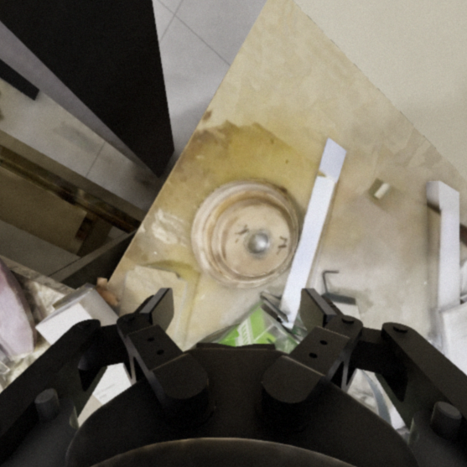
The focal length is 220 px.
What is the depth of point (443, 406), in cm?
5.8
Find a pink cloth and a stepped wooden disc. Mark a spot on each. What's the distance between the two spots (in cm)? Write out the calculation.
Pink cloth: at (11, 326), depth ≈ 23.7 cm
Stepped wooden disc: at (246, 229), depth ≈ 16.9 cm
Offset across the image ≈ 26.4 cm
Depth offset = 23.7 - 16.9 = 6.8 cm
Straight-line distance = √(offset across the image² + depth offset²) = √(26.4² + 6.8²) = 27.3 cm
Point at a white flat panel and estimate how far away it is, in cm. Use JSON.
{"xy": [456, 323], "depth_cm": 24.4}
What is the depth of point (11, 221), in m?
0.56
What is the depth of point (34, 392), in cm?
6.5
